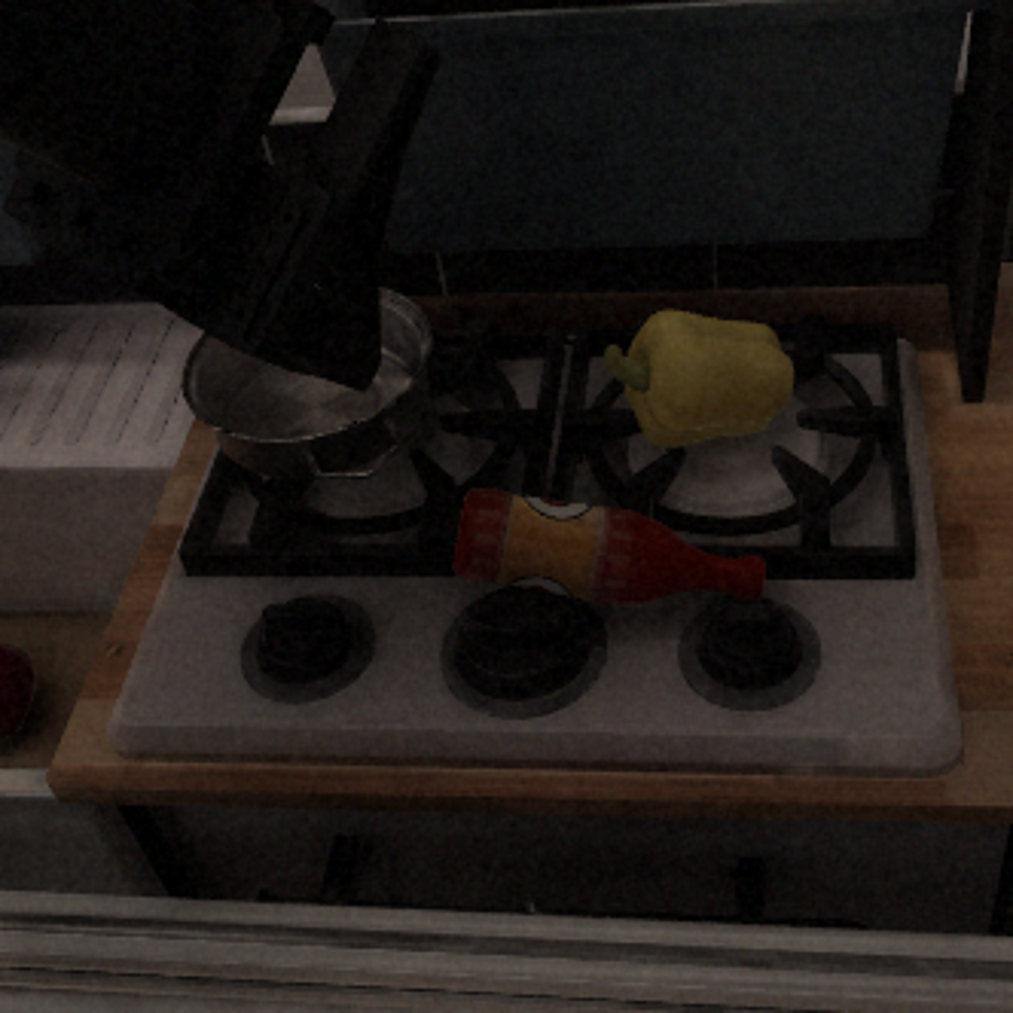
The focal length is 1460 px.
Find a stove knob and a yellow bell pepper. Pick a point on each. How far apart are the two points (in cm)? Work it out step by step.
Stove knob: pixel (495, 642), depth ≈ 49.8 cm
Yellow bell pepper: pixel (691, 385), depth ≈ 51.9 cm
Offset in the image plane ≈ 11.3 cm
Depth offset = 51.9 - 49.8 = 2.1 cm
Straight-line distance = √(offset in the image plane² + depth offset²) = √(11.3² + 2.1²) = 11.5 cm
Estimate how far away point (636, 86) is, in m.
0.55
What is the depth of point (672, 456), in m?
0.55
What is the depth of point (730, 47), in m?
0.54
